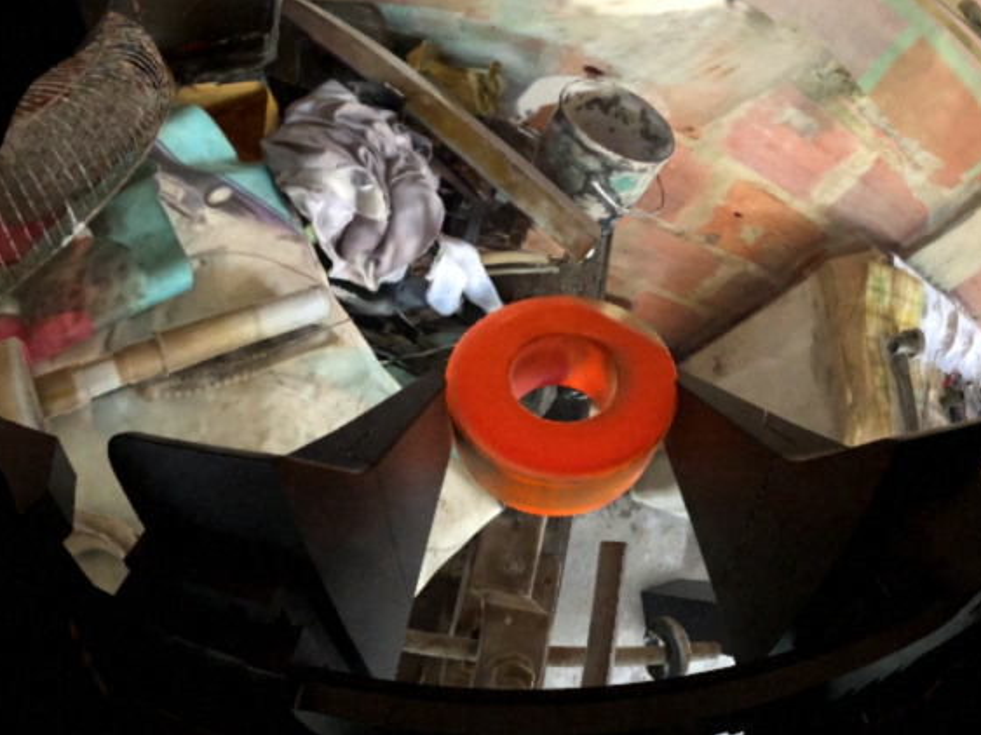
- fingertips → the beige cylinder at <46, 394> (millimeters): 231
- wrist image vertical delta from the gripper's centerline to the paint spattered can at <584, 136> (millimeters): 72 up
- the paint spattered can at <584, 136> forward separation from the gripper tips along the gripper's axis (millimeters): 423
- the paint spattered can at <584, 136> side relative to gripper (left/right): right
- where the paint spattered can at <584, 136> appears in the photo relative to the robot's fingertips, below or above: above
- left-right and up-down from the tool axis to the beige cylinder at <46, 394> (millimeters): 230 left, 23 down
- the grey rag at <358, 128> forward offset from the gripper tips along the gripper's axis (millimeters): 340
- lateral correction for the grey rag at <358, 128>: left
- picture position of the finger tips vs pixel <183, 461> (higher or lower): higher
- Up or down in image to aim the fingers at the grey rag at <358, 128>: up
